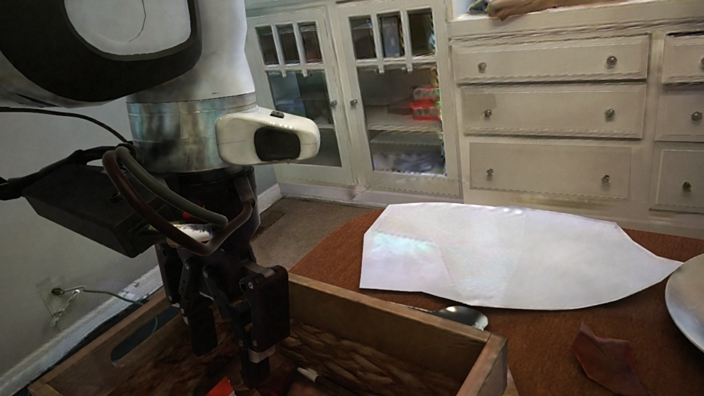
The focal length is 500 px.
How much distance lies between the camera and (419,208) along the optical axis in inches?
28.79

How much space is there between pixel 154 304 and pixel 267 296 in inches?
6.24

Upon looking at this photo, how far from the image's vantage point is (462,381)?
1.203 feet

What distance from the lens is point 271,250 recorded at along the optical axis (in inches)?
93.39

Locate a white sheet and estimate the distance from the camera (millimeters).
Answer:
(407, 243), 674 millimeters

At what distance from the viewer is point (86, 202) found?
28.5 centimetres

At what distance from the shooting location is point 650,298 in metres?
0.510

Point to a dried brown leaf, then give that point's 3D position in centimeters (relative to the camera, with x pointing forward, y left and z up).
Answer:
(616, 372), at (43.1, -22.8, -15.0)

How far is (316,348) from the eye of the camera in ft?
1.514

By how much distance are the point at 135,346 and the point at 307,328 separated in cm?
166.0

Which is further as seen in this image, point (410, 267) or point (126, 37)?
point (410, 267)

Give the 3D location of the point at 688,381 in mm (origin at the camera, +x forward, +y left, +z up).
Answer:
(418, -282, -153)

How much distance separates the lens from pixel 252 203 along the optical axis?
31.4cm

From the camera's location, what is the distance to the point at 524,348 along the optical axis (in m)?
0.480

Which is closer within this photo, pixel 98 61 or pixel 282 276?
pixel 98 61

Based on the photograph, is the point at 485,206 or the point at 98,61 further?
the point at 485,206

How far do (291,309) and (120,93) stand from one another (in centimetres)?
25.9

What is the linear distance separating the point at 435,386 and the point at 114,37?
12.66 inches

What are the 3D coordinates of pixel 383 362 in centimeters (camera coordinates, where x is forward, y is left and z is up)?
(41.1, -2.6, -13.6)
